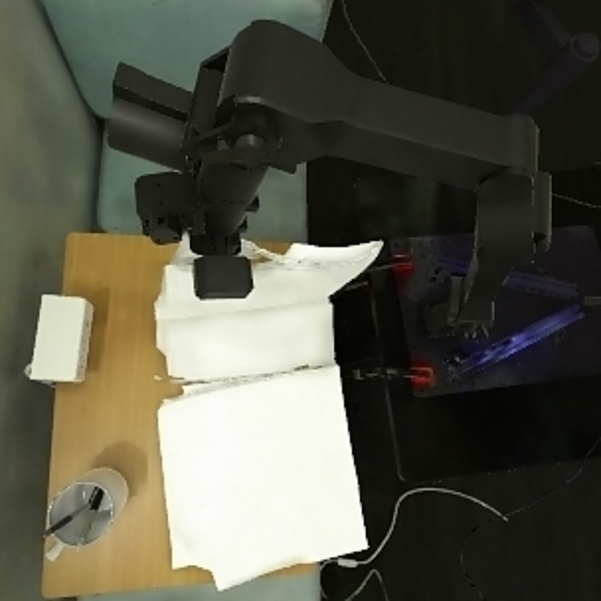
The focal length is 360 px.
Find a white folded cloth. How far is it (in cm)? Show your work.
Pixel: (250, 499)
Opposite edges: (158, 410), (345, 417)
Apparent size = √((345 − 158)² + (417 − 410)²) = 187 px
Real size ≈ 36.5 cm
Depth = focal length × real size / apparent size = 360 × 36.5 / 187 = 70.3 cm
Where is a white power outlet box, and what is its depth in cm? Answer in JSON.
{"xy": [66, 315], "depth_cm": 59.7}
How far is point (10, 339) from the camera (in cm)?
67.6
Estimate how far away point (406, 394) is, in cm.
66.0
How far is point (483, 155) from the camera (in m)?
0.24
